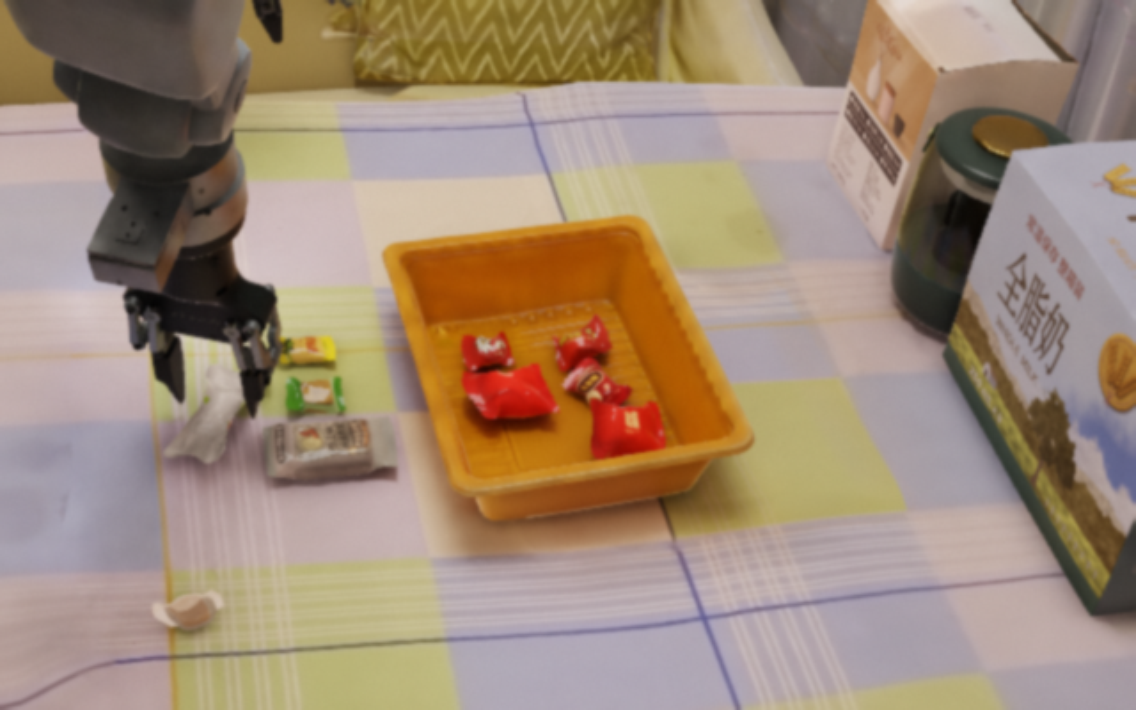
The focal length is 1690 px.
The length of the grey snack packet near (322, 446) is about 8.7 centimeters.
